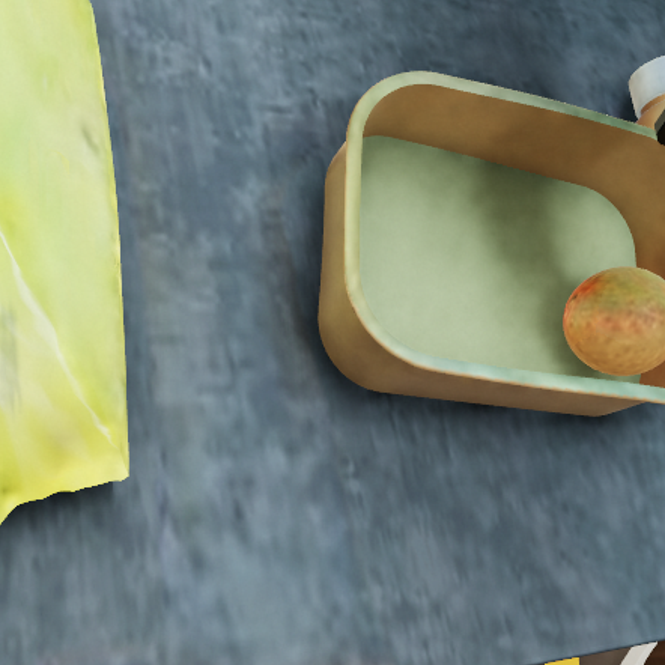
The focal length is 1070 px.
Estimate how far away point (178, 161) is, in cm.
41.4
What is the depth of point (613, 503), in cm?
45.8
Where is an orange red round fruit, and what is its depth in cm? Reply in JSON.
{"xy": [640, 309], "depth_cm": 43.4}
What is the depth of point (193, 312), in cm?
39.9
